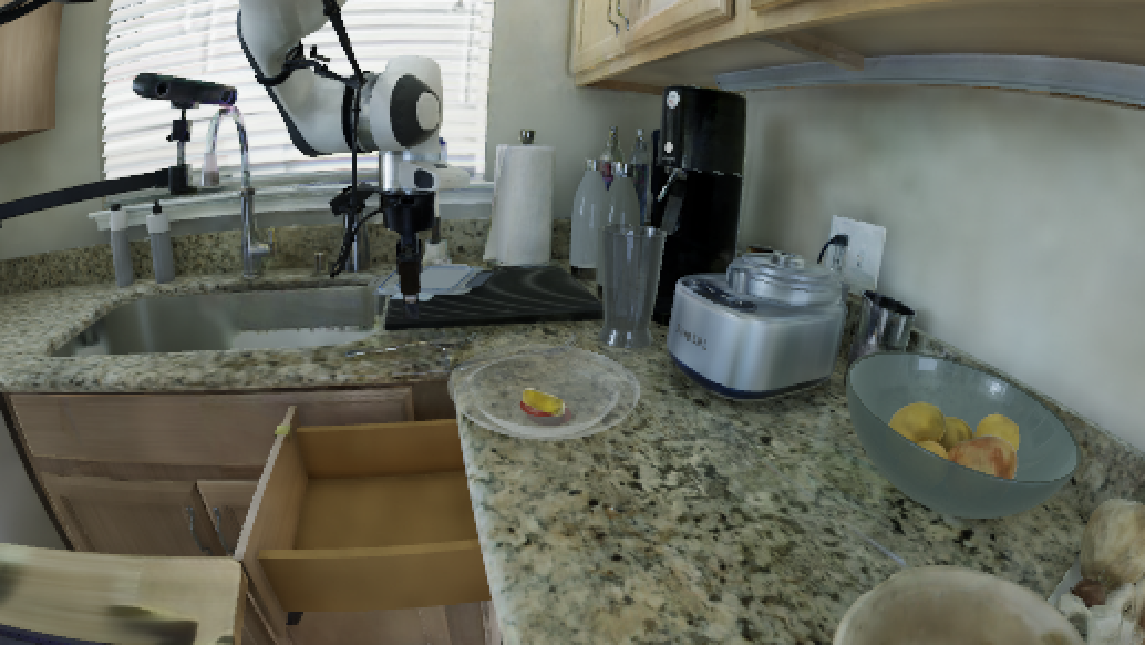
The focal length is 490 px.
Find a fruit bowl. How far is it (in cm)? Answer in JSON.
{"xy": [944, 386], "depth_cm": 52.1}
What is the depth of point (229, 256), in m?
1.05
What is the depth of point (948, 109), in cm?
53.3
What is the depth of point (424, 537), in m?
0.57
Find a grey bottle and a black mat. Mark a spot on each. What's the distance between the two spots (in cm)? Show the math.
Grey bottle: at (158, 238), depth ≈ 91.5 cm
Black mat: at (559, 287), depth ≈ 100.4 cm
Gap in the image plane ≈ 102.8 cm
Depth gap = 100.4 − 91.5 = 8.9 cm
Distance = √(gap in the image plane² + depth gap²) = √(102.8² + 8.9²) = 103.2 cm
